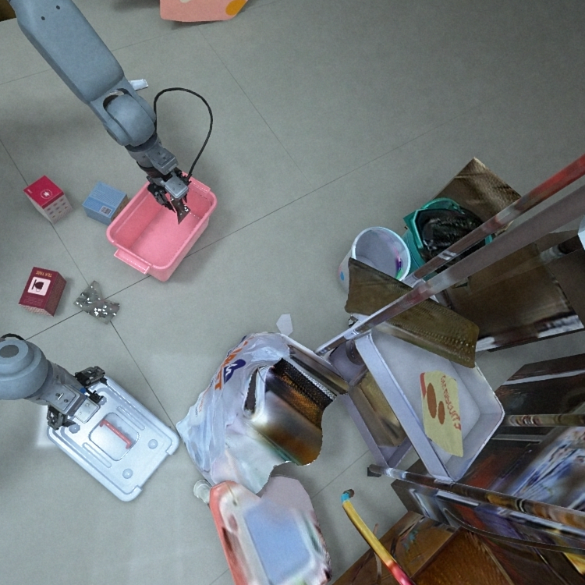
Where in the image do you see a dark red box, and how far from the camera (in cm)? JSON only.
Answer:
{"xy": [42, 294], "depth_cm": 106.5}

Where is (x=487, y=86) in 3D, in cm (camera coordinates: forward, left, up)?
(178.4, -83.6, 88.3)

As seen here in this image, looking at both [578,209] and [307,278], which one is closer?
[578,209]

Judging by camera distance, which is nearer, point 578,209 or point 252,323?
point 578,209

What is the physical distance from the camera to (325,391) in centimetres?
93.3

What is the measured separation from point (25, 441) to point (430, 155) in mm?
1588

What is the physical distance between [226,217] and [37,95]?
70.1cm

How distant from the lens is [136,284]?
3.947 feet

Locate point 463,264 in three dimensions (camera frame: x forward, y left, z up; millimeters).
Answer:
(485, -200, 32)

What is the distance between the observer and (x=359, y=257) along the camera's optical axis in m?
1.39

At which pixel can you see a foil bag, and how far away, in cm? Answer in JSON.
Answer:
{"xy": [104, 314], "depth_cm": 115.2}

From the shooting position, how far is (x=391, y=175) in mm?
1526

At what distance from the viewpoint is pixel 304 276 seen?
52.23 inches

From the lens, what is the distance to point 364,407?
102.8 cm

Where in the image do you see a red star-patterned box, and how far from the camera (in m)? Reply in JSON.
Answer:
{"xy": [52, 197], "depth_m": 1.114}

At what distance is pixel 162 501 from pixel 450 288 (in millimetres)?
978

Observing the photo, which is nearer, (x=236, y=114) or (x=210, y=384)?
(x=210, y=384)

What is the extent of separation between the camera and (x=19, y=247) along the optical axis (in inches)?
45.78

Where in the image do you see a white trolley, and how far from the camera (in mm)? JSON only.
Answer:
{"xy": [394, 399], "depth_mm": 833}

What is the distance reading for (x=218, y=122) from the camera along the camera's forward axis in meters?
1.43

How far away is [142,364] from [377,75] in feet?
4.60
